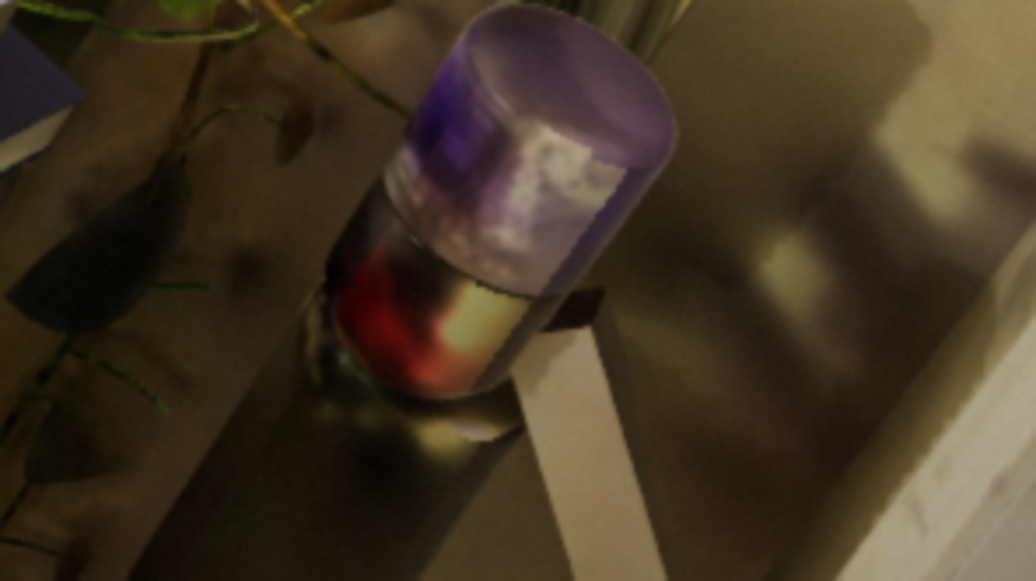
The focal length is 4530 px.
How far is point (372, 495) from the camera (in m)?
1.66
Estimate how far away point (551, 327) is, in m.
1.64
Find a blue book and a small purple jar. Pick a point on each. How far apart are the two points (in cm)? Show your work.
Blue book: pixel (33, 103), depth ≈ 156.0 cm
Small purple jar: pixel (463, 166), depth ≈ 159.5 cm
Difference across the image ≈ 15.3 cm
Depth difference = 159.5 - 156.0 = 3.5 cm
Straight-line distance = sqrt(difference across the image^2 + depth difference^2) = sqrt(15.3^2 + 3.5^2) = 15.7 cm
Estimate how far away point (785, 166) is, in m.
1.81
